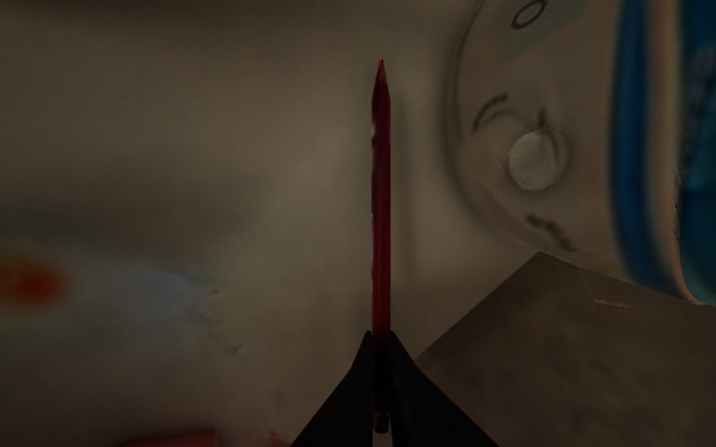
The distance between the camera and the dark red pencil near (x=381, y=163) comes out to 118mm.
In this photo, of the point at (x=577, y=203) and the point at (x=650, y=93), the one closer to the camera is the point at (x=650, y=93).
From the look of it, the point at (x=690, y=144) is 76mm from the camera.
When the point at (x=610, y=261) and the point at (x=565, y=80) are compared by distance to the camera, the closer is the point at (x=565, y=80).
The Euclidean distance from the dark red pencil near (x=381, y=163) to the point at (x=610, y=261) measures 110mm.
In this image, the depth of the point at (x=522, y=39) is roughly 112mm.
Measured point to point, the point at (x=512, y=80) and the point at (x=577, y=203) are 58mm apart.
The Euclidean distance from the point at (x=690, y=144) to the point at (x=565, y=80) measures 41mm.
